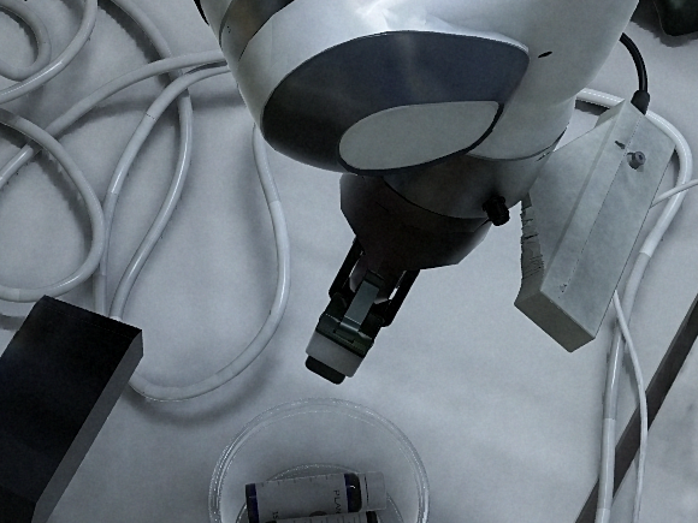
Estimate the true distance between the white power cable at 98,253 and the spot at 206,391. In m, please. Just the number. 0.11
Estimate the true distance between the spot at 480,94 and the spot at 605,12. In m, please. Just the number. 0.06
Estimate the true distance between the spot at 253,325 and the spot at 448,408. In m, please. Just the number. 0.13
